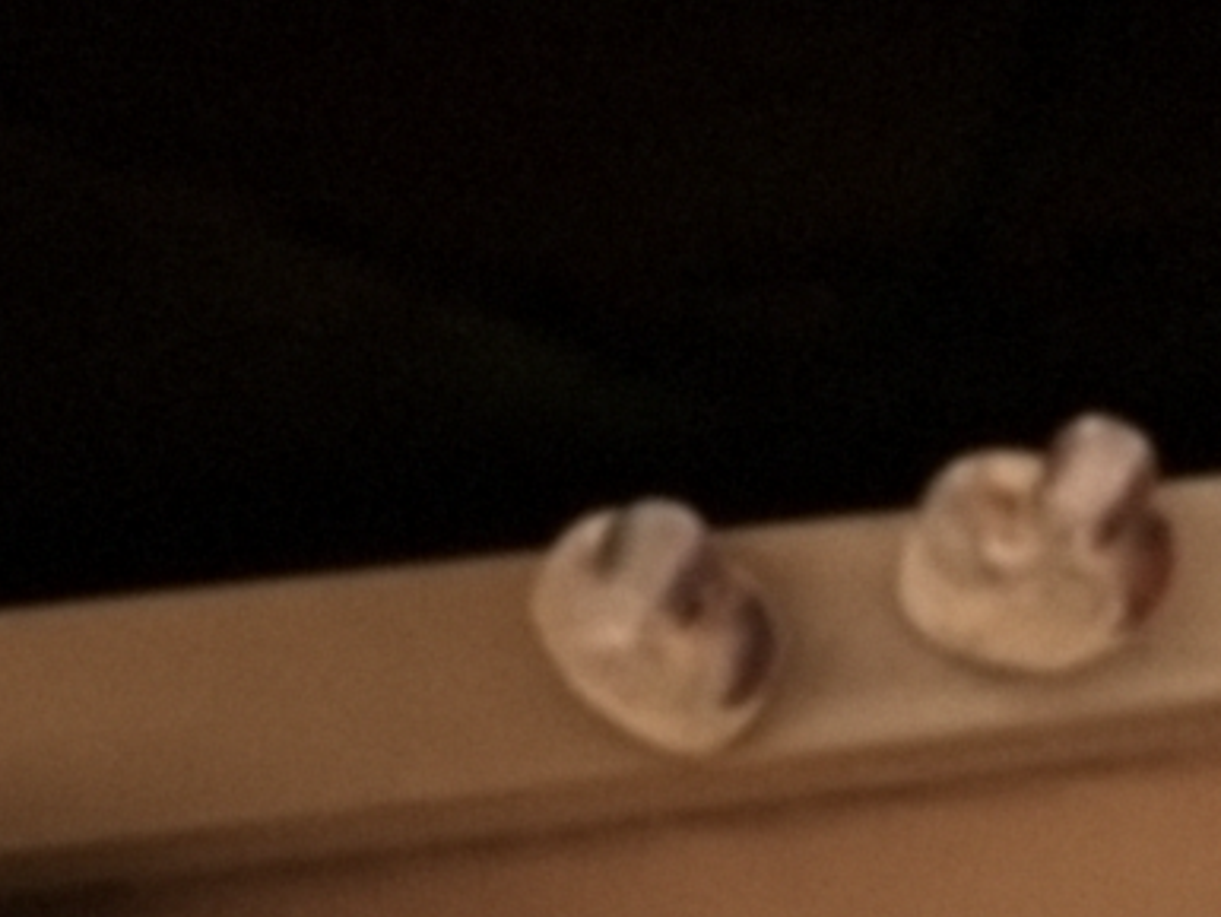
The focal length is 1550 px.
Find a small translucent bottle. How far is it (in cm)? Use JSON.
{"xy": [686, 613], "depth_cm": 50.0}
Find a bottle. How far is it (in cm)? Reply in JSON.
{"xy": [972, 550], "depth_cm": 53.5}
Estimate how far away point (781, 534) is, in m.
0.633
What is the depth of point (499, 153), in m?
0.450
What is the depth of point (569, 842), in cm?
102.7
